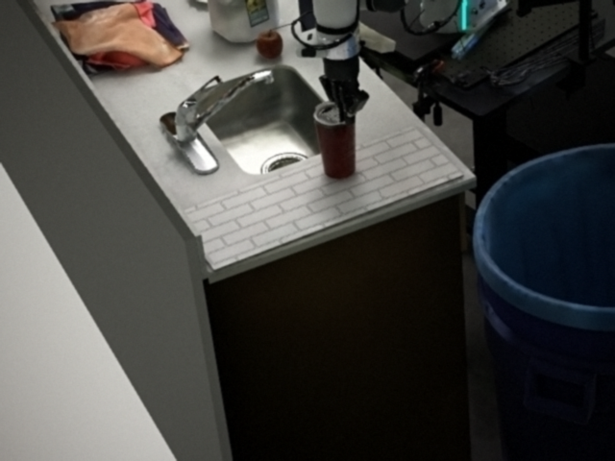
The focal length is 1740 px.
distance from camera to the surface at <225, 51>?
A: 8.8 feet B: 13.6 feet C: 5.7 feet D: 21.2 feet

B

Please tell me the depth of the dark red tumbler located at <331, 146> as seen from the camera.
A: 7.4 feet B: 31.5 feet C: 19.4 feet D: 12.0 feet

D

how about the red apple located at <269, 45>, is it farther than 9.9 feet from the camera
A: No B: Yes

B

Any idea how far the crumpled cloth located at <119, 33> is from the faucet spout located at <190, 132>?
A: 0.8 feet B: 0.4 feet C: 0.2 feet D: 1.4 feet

D

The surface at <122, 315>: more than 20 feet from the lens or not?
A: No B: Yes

A

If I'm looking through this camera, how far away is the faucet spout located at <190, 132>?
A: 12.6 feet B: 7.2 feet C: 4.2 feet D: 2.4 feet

A

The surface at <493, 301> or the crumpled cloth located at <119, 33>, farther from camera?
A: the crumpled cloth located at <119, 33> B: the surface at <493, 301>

A

